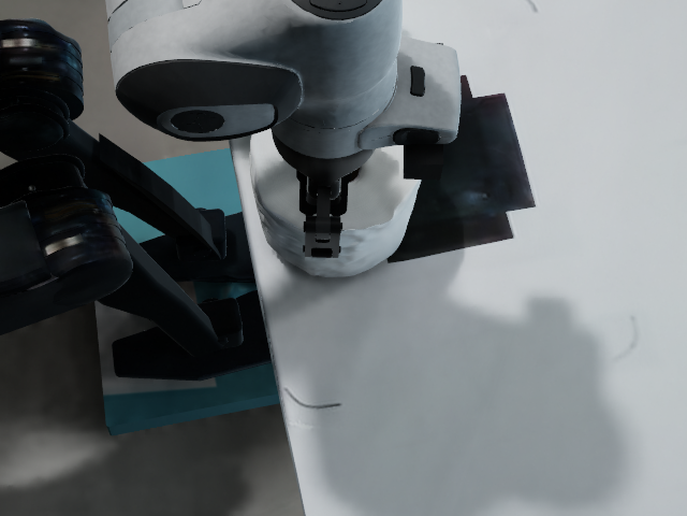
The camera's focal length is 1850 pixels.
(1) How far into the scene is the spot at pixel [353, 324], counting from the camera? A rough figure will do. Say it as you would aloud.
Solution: Five feet.
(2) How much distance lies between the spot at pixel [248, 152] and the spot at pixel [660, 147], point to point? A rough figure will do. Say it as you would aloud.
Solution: One foot.
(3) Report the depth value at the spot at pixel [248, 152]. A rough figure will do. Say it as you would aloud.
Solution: Five feet.
